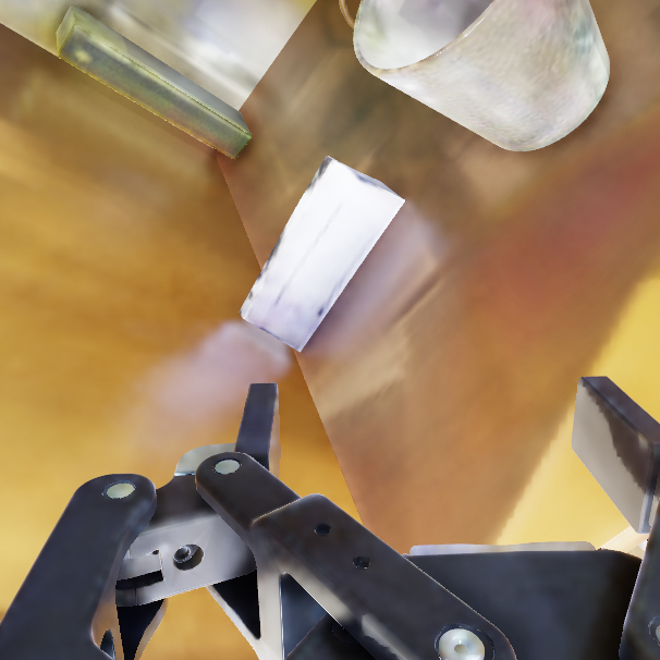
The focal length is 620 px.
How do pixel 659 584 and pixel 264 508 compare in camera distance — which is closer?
pixel 659 584

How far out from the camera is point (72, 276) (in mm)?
244

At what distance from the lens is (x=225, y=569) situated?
0.12 m

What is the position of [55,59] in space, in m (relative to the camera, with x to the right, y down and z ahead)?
(-0.171, -0.169, 0.388)

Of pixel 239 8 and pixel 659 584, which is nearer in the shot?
pixel 659 584

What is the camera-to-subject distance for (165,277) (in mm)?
290

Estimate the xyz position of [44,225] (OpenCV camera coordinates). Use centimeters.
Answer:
(-11.7, -4.3, 25.5)

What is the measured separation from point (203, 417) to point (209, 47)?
0.956 feet

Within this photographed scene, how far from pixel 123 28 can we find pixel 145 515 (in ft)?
1.24

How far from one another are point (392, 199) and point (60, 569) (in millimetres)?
233

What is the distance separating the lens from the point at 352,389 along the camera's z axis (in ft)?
0.93

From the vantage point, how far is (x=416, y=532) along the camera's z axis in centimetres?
23.5

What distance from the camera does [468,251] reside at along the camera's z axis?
0.848 ft

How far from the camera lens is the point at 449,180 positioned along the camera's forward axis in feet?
0.92

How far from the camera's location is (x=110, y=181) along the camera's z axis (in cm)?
32.2

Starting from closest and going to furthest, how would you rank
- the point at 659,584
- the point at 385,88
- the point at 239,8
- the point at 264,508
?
the point at 659,584, the point at 264,508, the point at 385,88, the point at 239,8

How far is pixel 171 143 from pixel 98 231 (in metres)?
0.16

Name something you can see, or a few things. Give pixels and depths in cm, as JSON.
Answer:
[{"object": "long thin box", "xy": [133, 71], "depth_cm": 37.1}, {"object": "white box", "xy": [322, 266], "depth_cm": 29.9}, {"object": "cup", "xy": [521, 5], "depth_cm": 18.3}, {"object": "cord", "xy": [350, 20], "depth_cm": 34.5}]
